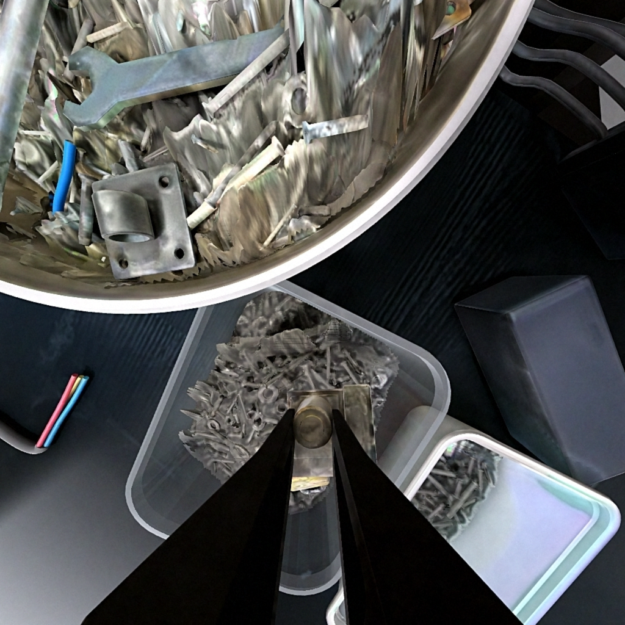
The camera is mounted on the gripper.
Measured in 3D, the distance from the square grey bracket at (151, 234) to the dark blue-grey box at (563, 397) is two hundred twenty-four millimetres.
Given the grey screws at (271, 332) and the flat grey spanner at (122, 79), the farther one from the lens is the grey screws.
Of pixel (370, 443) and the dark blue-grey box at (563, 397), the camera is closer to pixel (370, 443).
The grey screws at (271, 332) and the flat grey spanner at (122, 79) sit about one hundred thirty-seven millimetres from each other.
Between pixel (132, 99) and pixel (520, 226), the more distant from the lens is pixel (520, 226).
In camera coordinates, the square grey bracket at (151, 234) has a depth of seventy-six millimetres.
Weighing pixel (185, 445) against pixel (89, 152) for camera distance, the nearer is pixel (89, 152).
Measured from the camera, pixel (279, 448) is sixty-nine millimetres away.
